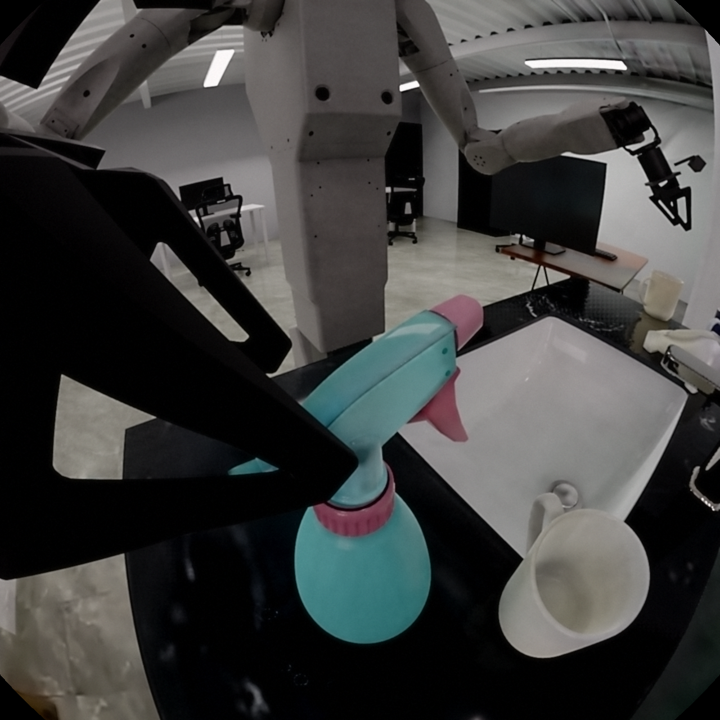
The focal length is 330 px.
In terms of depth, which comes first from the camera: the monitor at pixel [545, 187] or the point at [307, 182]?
point at [307, 182]
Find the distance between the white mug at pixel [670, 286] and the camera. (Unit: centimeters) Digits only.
45.7
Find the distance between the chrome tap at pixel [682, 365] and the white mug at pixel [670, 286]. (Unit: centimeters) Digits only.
46.1
